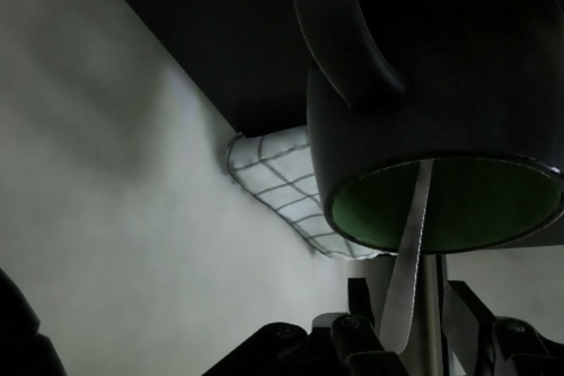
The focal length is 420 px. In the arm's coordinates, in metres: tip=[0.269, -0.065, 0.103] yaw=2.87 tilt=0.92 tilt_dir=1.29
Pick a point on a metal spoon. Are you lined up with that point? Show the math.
Metal spoon: pixel (406, 263)
Going straight down, the gripper lands at: (395, 54)
Offset right in the picture ≈ 0.006 m
Offset up in the picture ≈ -0.016 m
Picture right, in the arm's axes = (cos(yaw), sin(yaw)) = (cos(2.87), sin(2.87)) = (-0.963, 0.268)
Picture up, in the arm's axes = (-sin(yaw), cos(yaw)) = (-0.268, -0.963)
Move = offset right · picture right + offset up · picture up = 0.006 · (-0.963, 0.268) + (-0.016) · (-0.268, -0.963) = (-0.001, 0.017) m
New position = tip + move = (0.269, -0.065) + (-0.001, 0.017) = (0.268, -0.048) m
Length of the move = √((-0.001)² + 0.017²) = 0.017 m
Lined up (within 0.02 m)? 0.017 < 0.02, so yes
